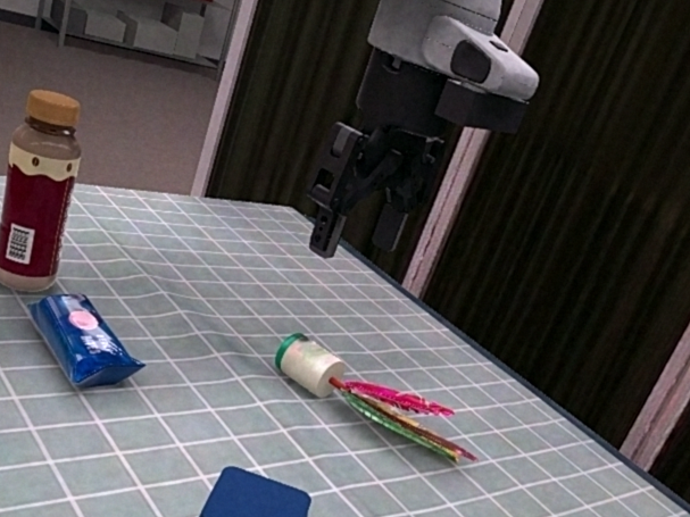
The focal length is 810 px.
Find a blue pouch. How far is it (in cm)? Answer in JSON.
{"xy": [66, 322], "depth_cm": 63.3}
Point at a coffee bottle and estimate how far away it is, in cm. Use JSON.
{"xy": [46, 207], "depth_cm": 68.5}
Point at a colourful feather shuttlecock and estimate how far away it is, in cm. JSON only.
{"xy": [322, 365], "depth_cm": 70.6}
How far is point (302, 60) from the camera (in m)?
1.355
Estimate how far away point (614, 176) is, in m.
1.161
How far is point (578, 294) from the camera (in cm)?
121.5
